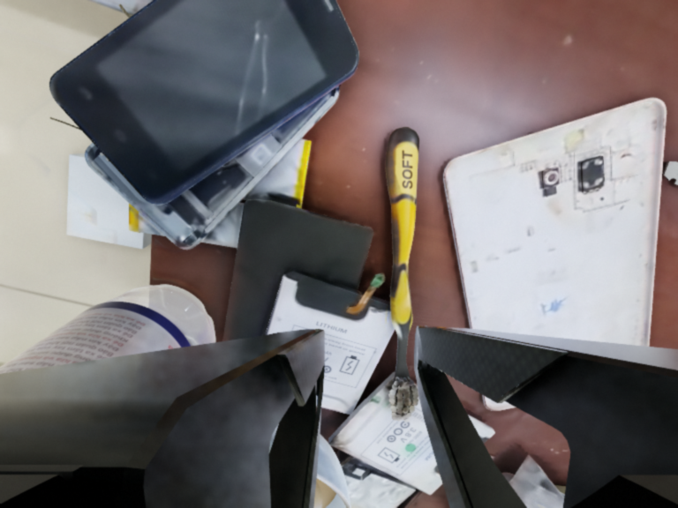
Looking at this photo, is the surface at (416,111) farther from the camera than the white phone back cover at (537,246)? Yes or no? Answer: No.
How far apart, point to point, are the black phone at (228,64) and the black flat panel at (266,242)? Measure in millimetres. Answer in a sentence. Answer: The actual distance between the black phone at (228,64) and the black flat panel at (266,242) is close to 83 mm.
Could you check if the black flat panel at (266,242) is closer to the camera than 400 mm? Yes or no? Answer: Yes.
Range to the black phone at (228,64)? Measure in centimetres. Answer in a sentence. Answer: Seen from the camera, the black phone at (228,64) lies at a depth of 11.9 cm.
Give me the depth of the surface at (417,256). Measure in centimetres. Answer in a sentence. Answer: The z-distance from the camera to the surface at (417,256) is 17.7 cm.
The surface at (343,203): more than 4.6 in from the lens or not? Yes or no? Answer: Yes.
